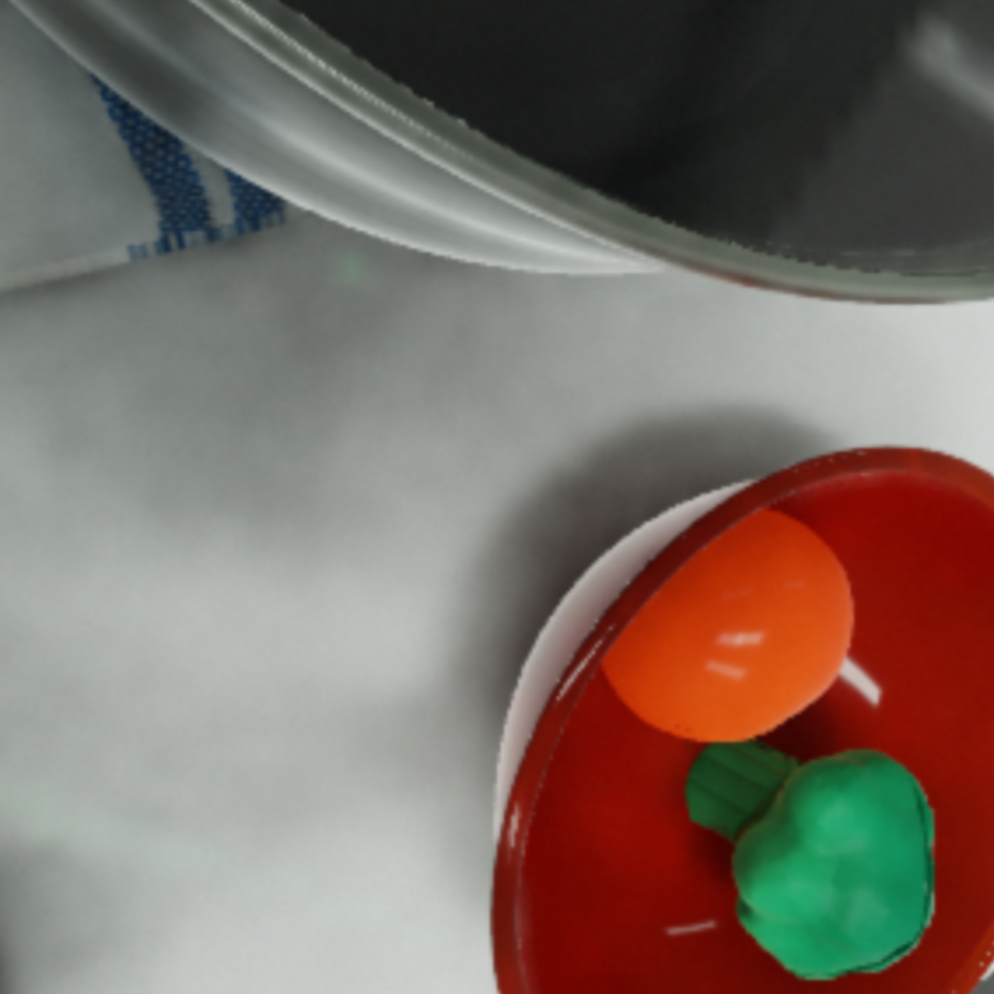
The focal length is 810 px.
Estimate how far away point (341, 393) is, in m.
0.174
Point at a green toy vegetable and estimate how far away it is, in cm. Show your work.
Location: (852, 904)
Opposite edges: (810, 760), (810, 979)
Apparent size = 979 − 760 = 219 px
Actual size ≈ 5.0 cm
Distance = focal length × actual size / apparent size = 810 × 5.0 / 219 = 18.5 cm
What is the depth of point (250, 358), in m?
0.166
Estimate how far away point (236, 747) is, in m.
0.178
